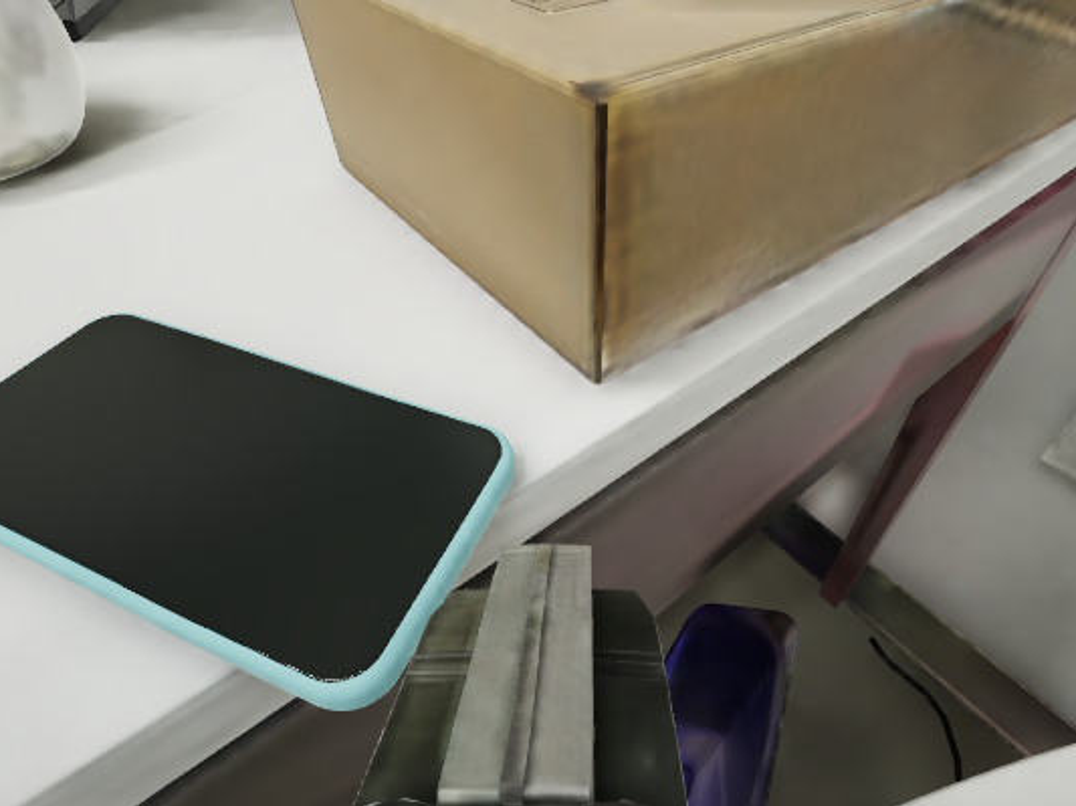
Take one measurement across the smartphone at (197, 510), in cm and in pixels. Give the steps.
Physical span ~ 7.4 cm
Opposite edges: (143, 619), (274, 357)
Span in the image = sqrt((274 - 143)**2 + (619 - 357)**2) = 293 px
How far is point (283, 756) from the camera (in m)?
0.15
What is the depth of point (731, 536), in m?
0.31
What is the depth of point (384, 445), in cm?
14.7
